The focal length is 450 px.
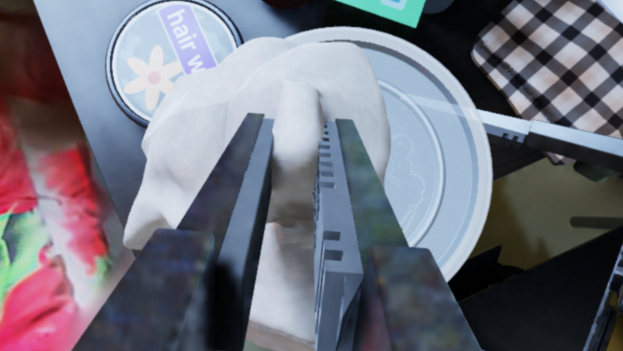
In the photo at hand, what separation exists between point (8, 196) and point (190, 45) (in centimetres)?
38.0

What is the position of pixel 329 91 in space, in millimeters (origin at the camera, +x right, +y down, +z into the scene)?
(4, -20, 107)

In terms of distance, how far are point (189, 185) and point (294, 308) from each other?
0.05 m

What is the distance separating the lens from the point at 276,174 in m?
0.08

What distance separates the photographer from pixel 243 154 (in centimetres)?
7.3

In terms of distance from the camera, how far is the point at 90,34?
0.971 ft

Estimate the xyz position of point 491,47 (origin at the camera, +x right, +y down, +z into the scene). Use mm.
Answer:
(113, -81, 298)

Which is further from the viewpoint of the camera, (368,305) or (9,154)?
(9,154)

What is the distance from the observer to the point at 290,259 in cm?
10.0

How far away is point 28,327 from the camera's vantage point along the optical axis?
0.48 m

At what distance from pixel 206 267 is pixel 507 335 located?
672 mm

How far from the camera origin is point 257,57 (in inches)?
5.18

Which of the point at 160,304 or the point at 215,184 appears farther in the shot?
the point at 215,184

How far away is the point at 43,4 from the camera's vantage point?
0.30m

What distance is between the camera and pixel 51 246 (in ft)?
1.70

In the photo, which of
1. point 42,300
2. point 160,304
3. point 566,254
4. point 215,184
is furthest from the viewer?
point 566,254

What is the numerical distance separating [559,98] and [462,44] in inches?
2.66

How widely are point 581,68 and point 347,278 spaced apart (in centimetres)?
30.1

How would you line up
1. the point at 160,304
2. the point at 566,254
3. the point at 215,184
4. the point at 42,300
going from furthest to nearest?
1. the point at 566,254
2. the point at 42,300
3. the point at 215,184
4. the point at 160,304

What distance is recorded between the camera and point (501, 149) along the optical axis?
30.1cm

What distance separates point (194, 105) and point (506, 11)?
24.4 centimetres

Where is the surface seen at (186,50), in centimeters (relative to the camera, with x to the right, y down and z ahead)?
(-7.6, -7.5, 26.9)

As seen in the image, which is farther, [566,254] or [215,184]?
[566,254]
